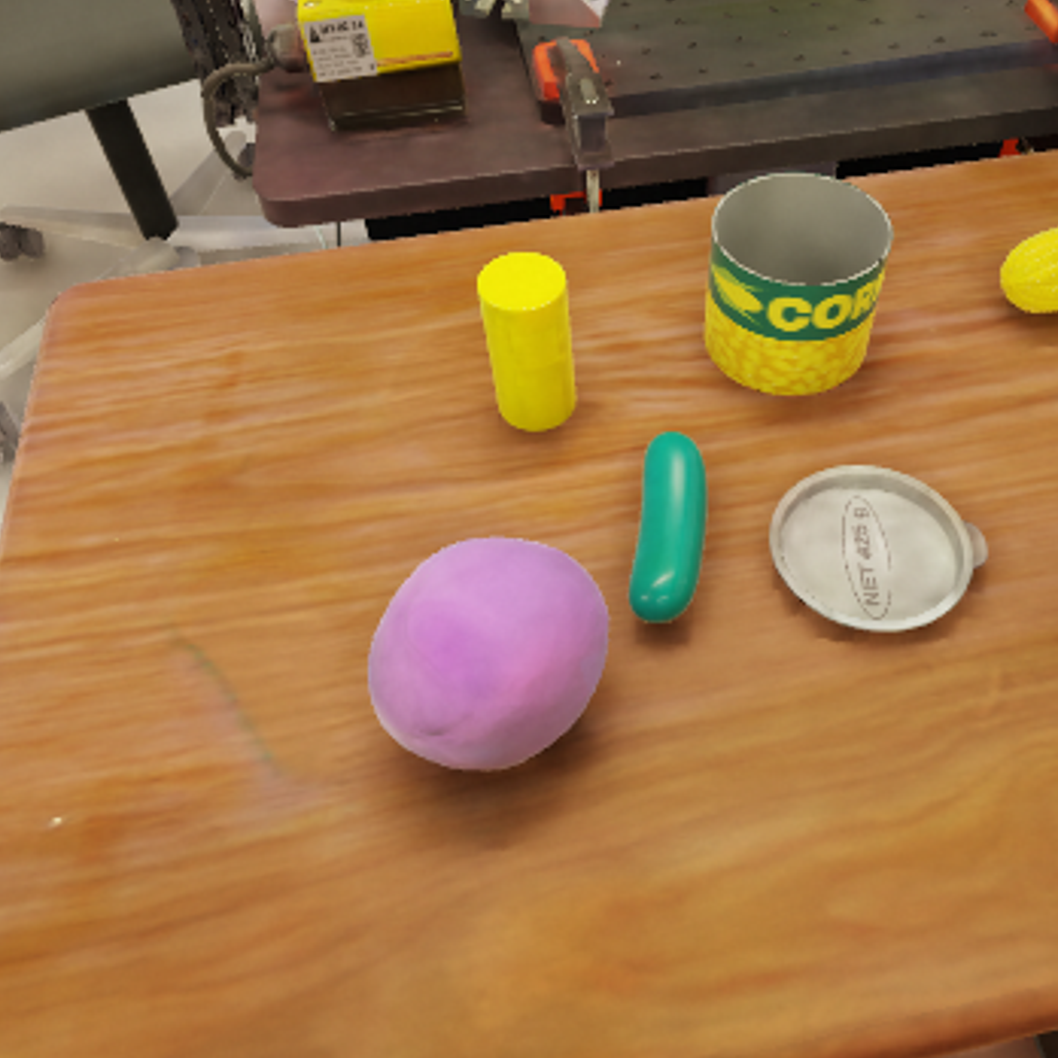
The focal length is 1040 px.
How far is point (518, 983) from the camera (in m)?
0.27
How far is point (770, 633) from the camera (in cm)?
33.1
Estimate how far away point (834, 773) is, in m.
0.30
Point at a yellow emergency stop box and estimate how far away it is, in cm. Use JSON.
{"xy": [405, 56], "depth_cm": 50.1}
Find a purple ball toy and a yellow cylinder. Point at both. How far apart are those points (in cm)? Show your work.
Purple ball toy: pixel (463, 667), depth ~ 26.6 cm
Yellow cylinder: pixel (521, 335), depth ~ 34.8 cm
Difference in the image plane ~ 9.7 cm
Depth difference = 34.8 - 26.6 = 8.2 cm
Distance = sqrt(difference in the image plane**2 + depth difference**2) = sqrt(9.7**2 + 8.2**2) = 12.7 cm
